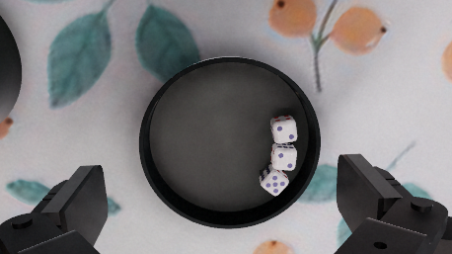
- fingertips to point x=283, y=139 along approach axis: 3.5 centimeters.
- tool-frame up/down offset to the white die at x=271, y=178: Down by 1.6 centimeters.
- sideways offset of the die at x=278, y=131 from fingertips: Right by 2.7 centimeters.
